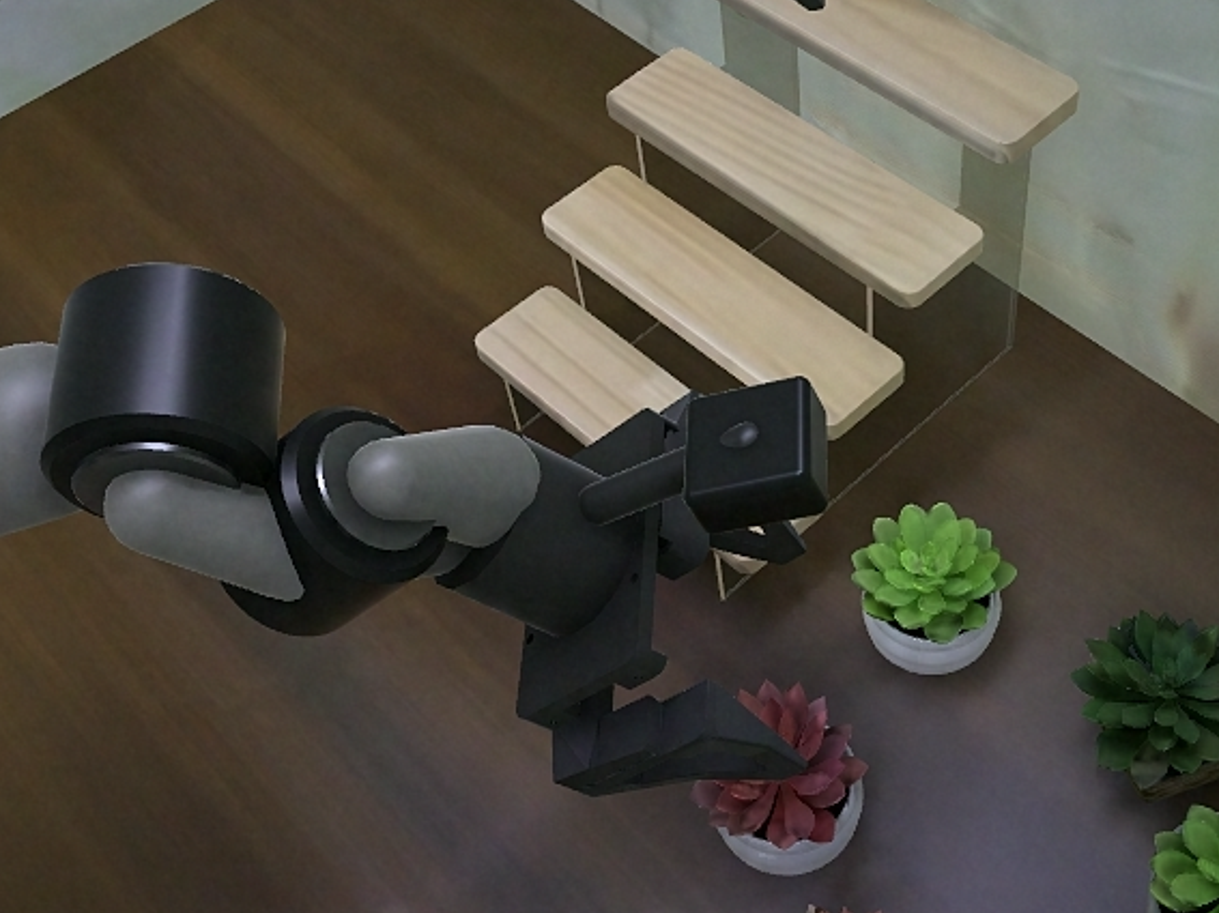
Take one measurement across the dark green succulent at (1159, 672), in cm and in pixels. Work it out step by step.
Physical span: about 7.7 cm
Opposite edges: (1139, 610), (1195, 785)
Span in pixels = sqrt((1195 - 1139)^2 + (785 - 610)^2) = 184 px
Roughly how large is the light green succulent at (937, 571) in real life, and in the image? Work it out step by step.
Physical span: about 7.4 cm
Opposite edges: (884, 656), (970, 520)
Span in pixels = sqrt((970 - 884)^2 + (656 - 520)^2) = 161 px
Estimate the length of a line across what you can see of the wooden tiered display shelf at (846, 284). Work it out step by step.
Physical span: about 20.6 cm
Opposite edges: (640, 174), (995, 364)
Span in pixels = sqrt((995 - 640)^2 + (364 - 174)^2) = 403 px
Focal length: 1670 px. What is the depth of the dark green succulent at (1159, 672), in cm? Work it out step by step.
Distance = focal length * physical span / span in pixels = 1670 * 7.7 / 184 = 69.9 cm
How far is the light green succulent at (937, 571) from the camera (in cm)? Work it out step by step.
Distance = focal length * physical span / span in pixels = 1670 * 7.4 / 161 = 76.8 cm
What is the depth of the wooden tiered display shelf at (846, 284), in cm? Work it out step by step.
Distance = focal length * physical span / span in pixels = 1670 * 20.6 / 403 = 85.4 cm
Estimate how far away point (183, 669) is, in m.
0.790
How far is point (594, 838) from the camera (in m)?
0.722
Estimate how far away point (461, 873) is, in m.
0.716
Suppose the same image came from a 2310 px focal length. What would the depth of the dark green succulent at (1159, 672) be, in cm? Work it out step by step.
Distance = focal length * physical span / span in pixels = 2310 * 7.7 / 184 = 96.7 cm
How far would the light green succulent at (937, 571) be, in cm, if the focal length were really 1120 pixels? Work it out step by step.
Distance = focal length * physical span / span in pixels = 1120 * 7.4 / 161 = 51.5 cm
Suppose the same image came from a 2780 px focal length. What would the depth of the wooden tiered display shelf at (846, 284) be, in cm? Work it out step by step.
Distance = focal length * physical span / span in pixels = 2780 * 20.6 / 403 = 142.1 cm
